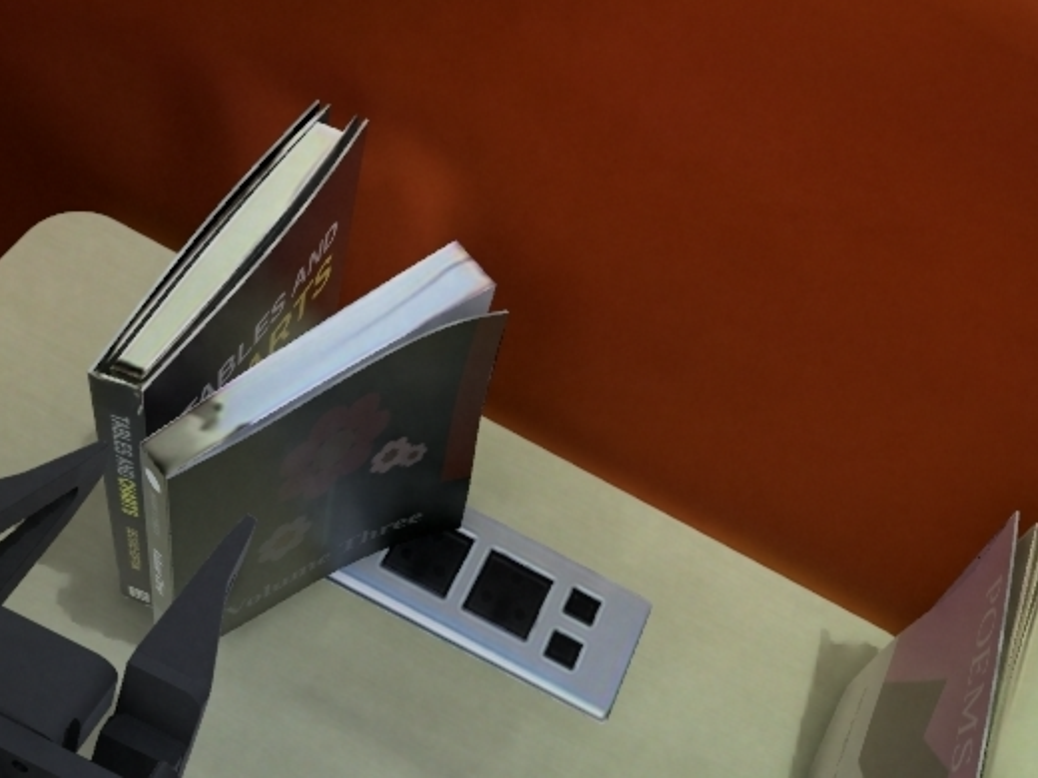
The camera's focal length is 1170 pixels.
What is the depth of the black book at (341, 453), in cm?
45.8
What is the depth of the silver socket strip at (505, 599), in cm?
59.4
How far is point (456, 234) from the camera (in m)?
0.555
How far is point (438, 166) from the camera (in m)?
0.524
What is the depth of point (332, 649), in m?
0.560
